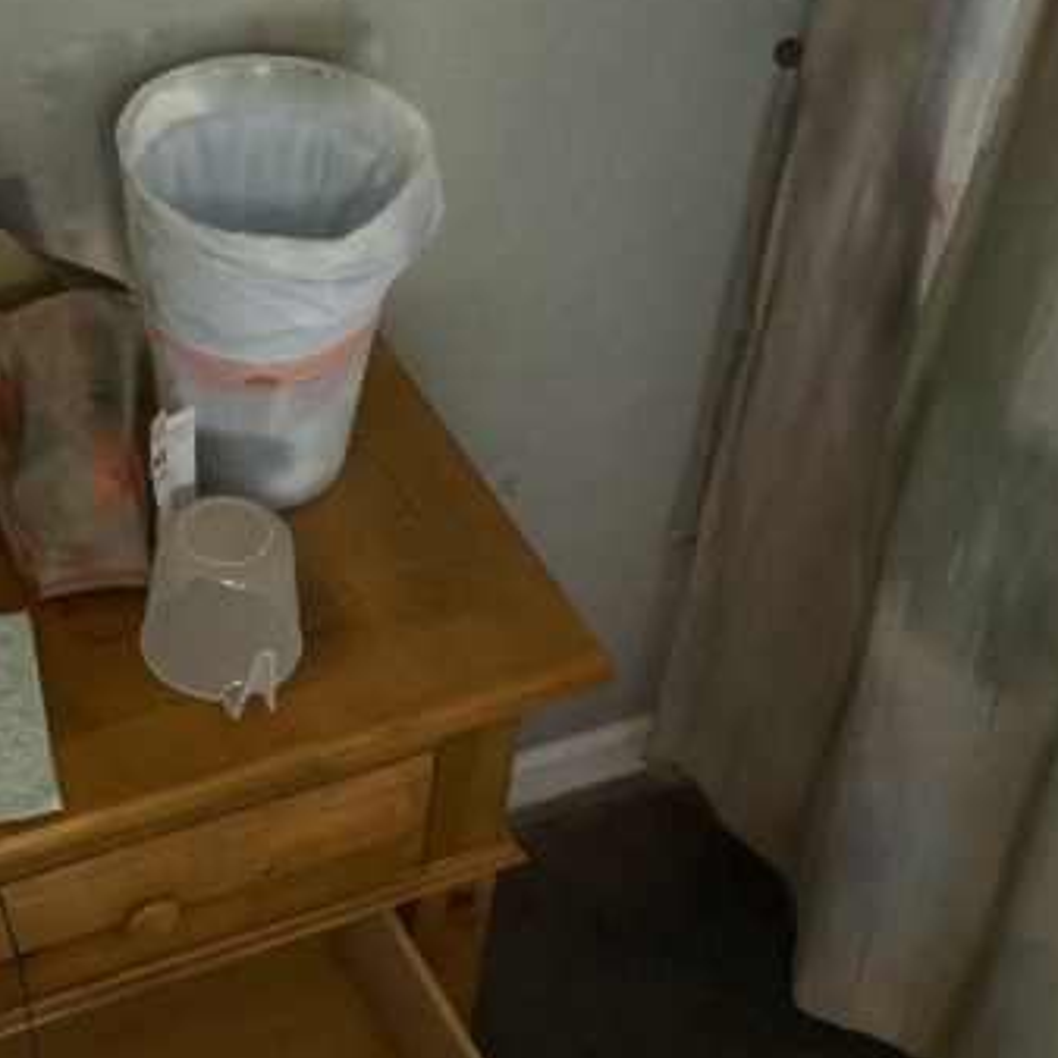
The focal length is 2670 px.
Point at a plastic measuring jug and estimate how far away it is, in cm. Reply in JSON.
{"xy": [218, 579], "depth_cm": 205.9}
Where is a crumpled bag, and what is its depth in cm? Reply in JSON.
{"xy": [42, 481], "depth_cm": 210.8}
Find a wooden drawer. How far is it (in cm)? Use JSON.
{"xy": [152, 908], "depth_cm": 219.4}
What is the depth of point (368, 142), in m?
2.18
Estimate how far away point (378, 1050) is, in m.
2.48
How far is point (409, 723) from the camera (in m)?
2.13
